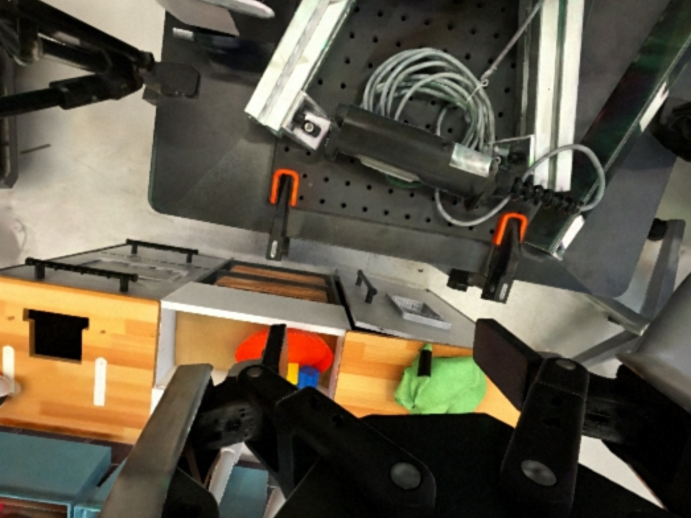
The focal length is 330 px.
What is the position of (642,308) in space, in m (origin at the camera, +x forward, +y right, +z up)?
(1.148, 0.904, -0.157)

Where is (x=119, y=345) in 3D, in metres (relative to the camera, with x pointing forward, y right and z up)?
(0.538, -0.400, -0.152)

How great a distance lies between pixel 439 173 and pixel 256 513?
0.513 m

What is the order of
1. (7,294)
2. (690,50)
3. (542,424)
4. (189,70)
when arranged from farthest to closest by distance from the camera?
(7,294), (690,50), (189,70), (542,424)

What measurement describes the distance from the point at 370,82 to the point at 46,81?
118.1 cm

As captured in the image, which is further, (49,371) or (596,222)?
(49,371)

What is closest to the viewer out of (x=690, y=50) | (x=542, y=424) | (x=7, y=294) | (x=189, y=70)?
(x=542, y=424)

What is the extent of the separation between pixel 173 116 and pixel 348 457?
0.419m

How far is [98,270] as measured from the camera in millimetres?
570

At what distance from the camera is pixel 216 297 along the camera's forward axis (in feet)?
2.030

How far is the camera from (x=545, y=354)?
13.1 cm

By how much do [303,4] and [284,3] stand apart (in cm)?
6.5

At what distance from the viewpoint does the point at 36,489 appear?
40.6cm

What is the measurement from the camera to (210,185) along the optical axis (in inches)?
15.29

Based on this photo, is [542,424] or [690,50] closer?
[542,424]

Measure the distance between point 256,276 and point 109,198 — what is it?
0.600 metres

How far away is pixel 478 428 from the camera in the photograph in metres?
0.089

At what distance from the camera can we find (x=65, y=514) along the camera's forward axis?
1.393 ft

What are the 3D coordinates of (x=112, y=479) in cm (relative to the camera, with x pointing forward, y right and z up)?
(45.3, -35.2, -33.1)

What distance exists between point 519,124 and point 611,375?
1.333 metres

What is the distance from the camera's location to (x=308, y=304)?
697mm

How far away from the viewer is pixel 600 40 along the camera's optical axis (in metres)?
0.412
